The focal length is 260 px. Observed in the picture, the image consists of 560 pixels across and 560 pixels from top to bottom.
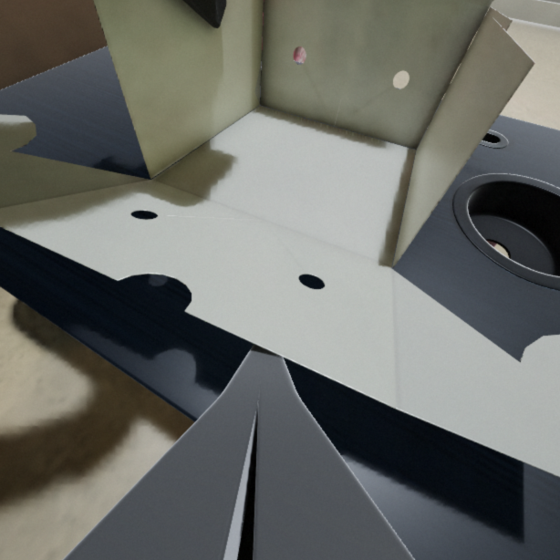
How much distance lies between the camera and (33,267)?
147mm

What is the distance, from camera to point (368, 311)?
0.293 feet

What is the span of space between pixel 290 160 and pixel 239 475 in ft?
0.588

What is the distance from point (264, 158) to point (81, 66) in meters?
0.276

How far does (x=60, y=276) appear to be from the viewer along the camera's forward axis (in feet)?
0.475

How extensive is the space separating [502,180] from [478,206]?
0.023 metres

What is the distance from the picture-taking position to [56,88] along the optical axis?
256 millimetres

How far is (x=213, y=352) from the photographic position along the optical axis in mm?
125

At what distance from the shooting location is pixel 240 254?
0.333ft

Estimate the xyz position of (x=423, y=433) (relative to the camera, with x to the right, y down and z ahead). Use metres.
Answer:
(0.061, 0.066, 0.109)

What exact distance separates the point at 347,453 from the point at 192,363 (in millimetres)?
78

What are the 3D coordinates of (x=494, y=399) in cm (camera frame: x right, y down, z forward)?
(5.6, 3.1, 6.7)

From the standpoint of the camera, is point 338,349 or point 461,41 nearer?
point 338,349

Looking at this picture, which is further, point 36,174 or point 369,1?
point 369,1

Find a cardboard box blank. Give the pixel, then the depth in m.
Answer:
[171, 64], 0.132 m

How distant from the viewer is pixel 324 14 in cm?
17.4

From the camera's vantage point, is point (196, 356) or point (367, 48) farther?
point (367, 48)

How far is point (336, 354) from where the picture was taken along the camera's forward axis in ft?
0.227
